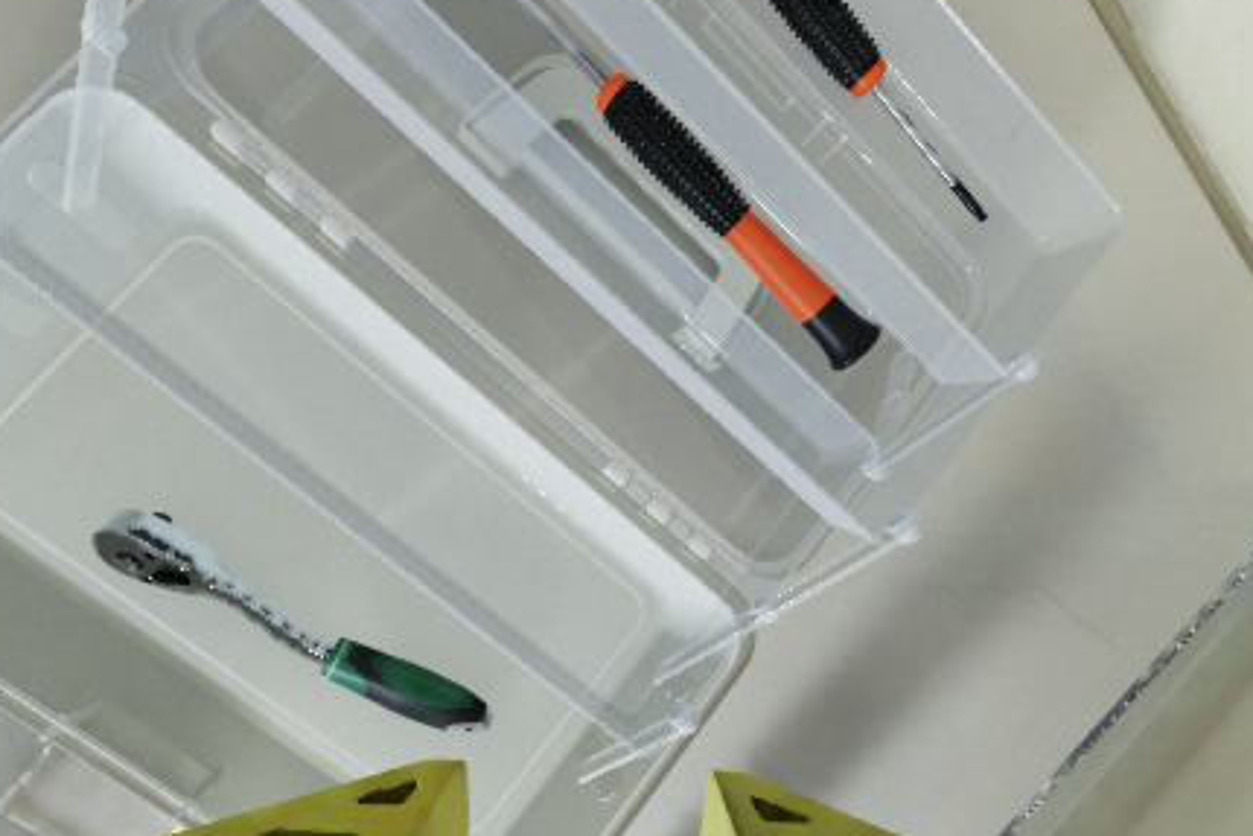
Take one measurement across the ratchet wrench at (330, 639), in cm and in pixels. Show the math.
Actual span ≈ 15.1 cm
Endpoints: (102, 522), (492, 723)
Apparent span = √((492 - 102)² + (723 - 522)²) = 439 px
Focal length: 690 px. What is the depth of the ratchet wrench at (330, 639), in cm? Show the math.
Distance from the camera = focal length × actual span / apparent span = 690 × 15.1 / 439 = 23.7 cm
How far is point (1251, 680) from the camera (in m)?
0.409
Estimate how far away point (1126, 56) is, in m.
0.368
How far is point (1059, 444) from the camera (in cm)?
35.5
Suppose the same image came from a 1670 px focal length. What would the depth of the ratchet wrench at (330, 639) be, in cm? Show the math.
Distance from the camera = focal length × actual span / apparent span = 1670 × 15.1 / 439 = 57.4 cm
